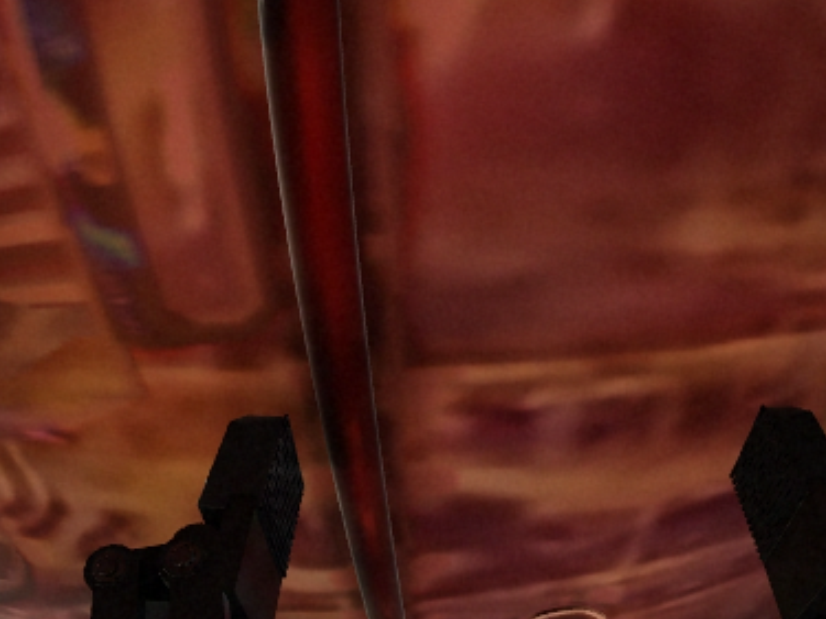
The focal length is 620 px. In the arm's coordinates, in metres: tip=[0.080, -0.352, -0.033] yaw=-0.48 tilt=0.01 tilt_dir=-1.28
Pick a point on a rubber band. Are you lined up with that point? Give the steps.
Rubber band: at (573, 609)
Spot straight below the gripper: (525, 408)
Offset right in the image ≈ 0.018 m
Offset up in the image ≈ -0.069 m
Image right, in the arm's axes = (cos(yaw), sin(yaw)) = (cos(-0.48), sin(-0.48)) = (0.887, -0.462)
Image up, in the arm's axes = (-sin(yaw), cos(yaw)) = (0.462, 0.887)
Move = offset right × image right + offset up × image up = 0.018 × (0.887, -0.462) + (-0.069) × (0.462, 0.887) = (-0.016, -0.070) m
New position = tip + move = (0.080, -0.352) + (-0.016, -0.070) = (0.064, -0.422) m
Distance to move = √((-0.016)² + (-0.070)²) = 0.072 m
Lined up (within 0.02 m)? 0.072 ≥ 0.02, so no
